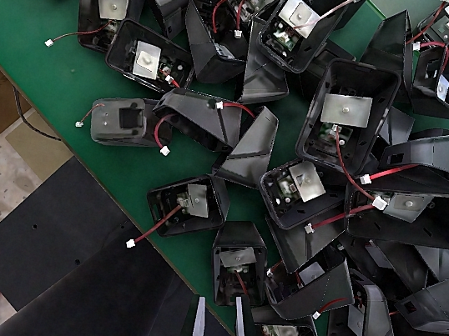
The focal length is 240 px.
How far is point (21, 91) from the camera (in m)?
0.219
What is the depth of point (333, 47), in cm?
18.8
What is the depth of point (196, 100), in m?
0.167
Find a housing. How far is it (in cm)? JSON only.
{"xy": [235, 248], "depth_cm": 19.3}
